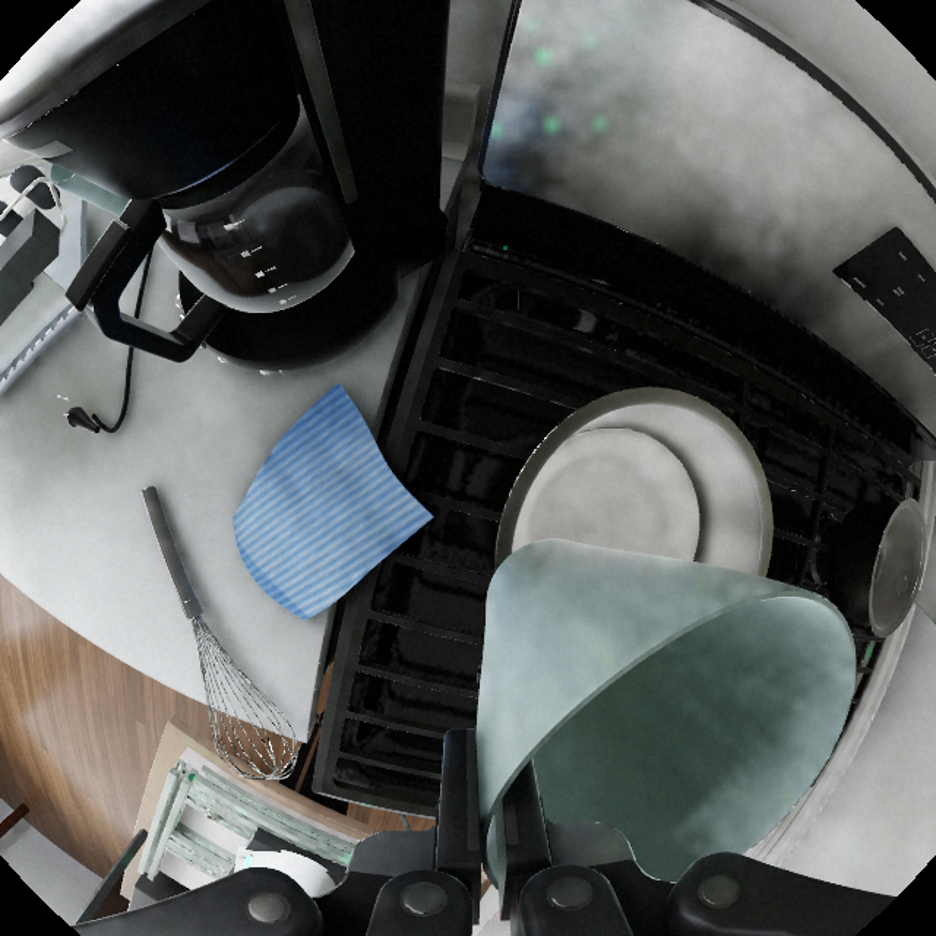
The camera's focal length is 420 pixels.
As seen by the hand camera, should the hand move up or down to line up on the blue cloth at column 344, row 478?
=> up
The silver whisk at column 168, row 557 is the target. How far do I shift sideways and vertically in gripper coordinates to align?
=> left 27.2 cm and down 2.6 cm
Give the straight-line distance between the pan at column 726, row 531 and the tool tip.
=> 27.0 cm
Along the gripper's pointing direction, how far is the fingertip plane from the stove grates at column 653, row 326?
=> 25.4 cm
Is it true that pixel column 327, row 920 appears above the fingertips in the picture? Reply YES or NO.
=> NO
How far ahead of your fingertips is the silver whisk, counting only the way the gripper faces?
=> 22.7 cm
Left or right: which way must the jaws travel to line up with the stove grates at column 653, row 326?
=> right
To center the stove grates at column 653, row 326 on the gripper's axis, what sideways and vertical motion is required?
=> right 15.6 cm and up 17.5 cm
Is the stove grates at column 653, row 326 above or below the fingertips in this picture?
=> above
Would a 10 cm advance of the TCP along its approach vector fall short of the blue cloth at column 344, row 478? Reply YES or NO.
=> YES
